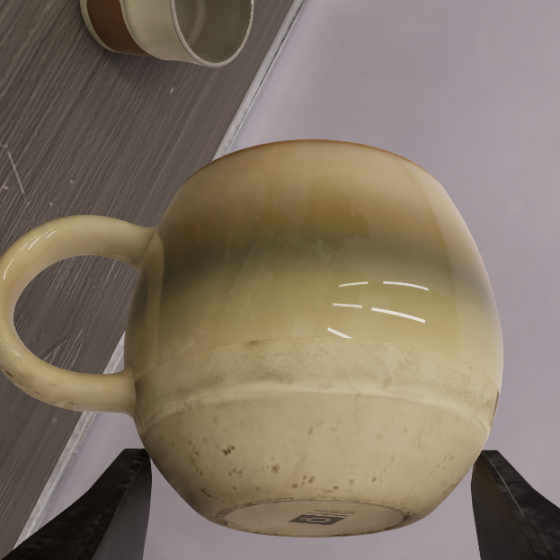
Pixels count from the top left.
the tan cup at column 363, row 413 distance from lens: 169 mm.
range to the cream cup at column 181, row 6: 510 mm.
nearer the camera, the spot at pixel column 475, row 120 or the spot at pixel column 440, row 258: The spot at pixel column 440, row 258.
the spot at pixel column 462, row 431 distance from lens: 182 mm.
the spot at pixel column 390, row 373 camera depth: 170 mm.
